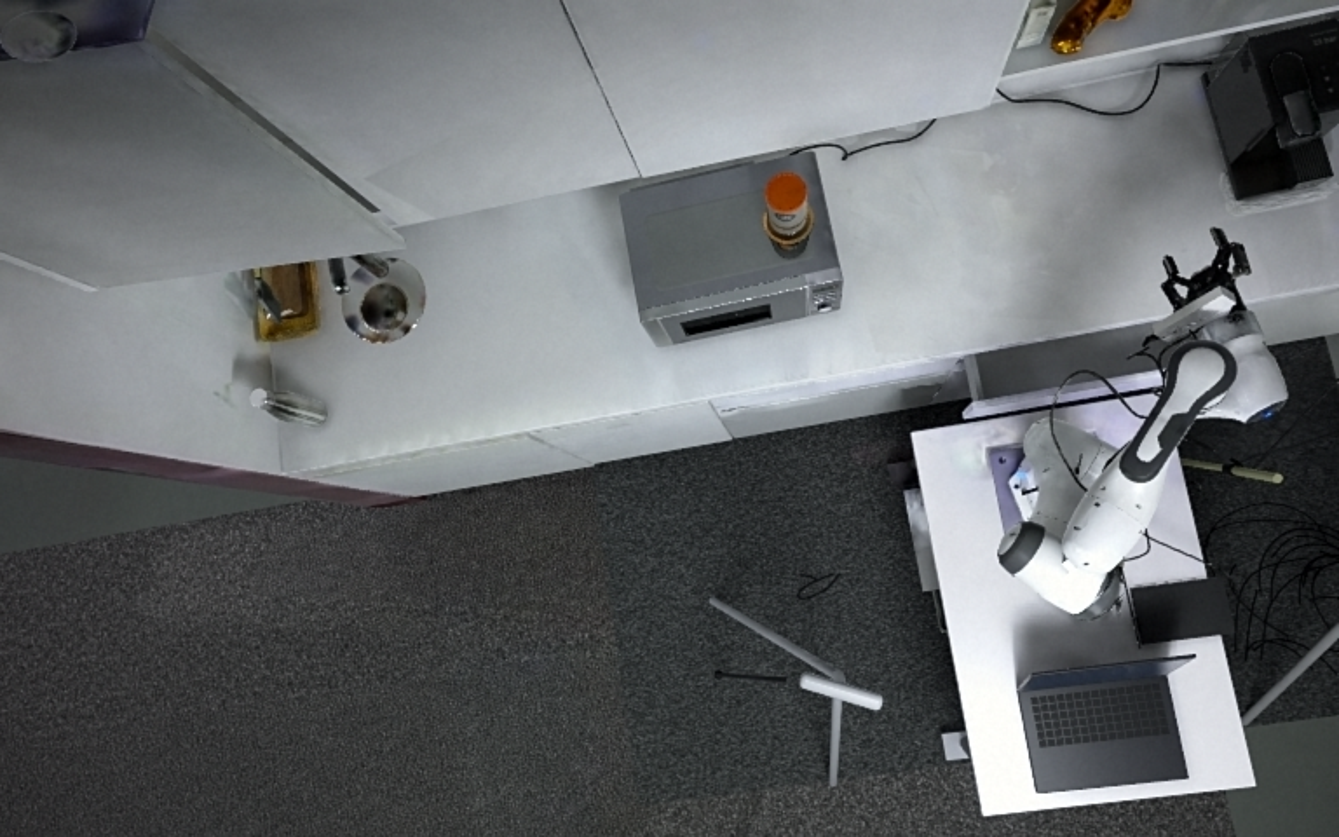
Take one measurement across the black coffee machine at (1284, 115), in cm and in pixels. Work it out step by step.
True size ≈ 34.2 cm
Edges: (1265, 33), (1301, 188)
Apparent size = √((1301 − 1265)² + (188 − 33)²) = 159 px
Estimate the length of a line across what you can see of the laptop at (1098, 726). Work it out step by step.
True size ≈ 33.0 cm
Edges: (1025, 734), (1176, 718)
Apparent size = √((1176 − 1025)² + (734 − 718)²) = 152 px
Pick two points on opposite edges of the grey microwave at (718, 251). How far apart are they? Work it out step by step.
True size ≈ 43.2 cm
Edges: (631, 270), (831, 228)
Apparent size = √((831 − 631)² + (270 − 228)²) = 204 px
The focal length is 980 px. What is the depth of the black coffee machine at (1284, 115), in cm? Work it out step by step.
Depth = focal length × true size ÷ apparent size = 980 × 34.2 ÷ 159 = 210.8 cm
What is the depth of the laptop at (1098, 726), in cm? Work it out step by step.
Depth = focal length × true size ÷ apparent size = 980 × 33.0 ÷ 152 = 212.8 cm
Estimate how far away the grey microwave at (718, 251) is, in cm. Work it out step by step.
Depth = focal length × true size ÷ apparent size = 980 × 43.2 ÷ 204 = 207.5 cm
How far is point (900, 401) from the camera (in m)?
2.828
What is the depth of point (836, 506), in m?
3.099
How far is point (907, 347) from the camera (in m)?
2.243
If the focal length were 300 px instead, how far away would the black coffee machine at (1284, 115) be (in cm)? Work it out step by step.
Depth = focal length × true size ÷ apparent size = 300 × 34.2 ÷ 159 = 64.5 cm
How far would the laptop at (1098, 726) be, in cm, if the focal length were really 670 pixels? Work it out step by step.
Depth = focal length × true size ÷ apparent size = 670 × 33.0 ÷ 152 = 145.5 cm
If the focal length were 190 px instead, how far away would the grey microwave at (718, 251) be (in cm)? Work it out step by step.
Depth = focal length × true size ÷ apparent size = 190 × 43.2 ÷ 204 = 40.2 cm
